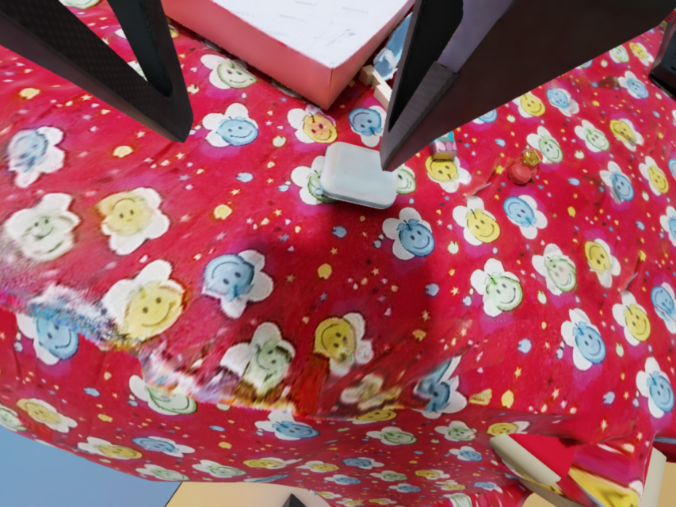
Prompt: So how far is the white earbud case near (362, 181) from the spot at pixel (16, 146), in cm? A rough figure will do.
Response: Roughly 22cm

Prompt: So how far is the spot at pixel (16, 459) from the spot at pixel (670, 459), in cm? A rough figure will do.
Response: Roughly 95cm

Prompt: So how far is the spot at pixel (353, 393) from the spot at pixel (12, 375), in cm? A rough figure will do.
Response: Roughly 22cm

Prompt: So how far is the spot at pixel (573, 234) from the spot at pixel (578, 315), in cm? A rough figure will do.
Response: Roughly 7cm

Prompt: Estimate the distance between the camera and the white earbud case near (362, 181). (Unit: cm) A rough figure will do.
Response: Roughly 18cm

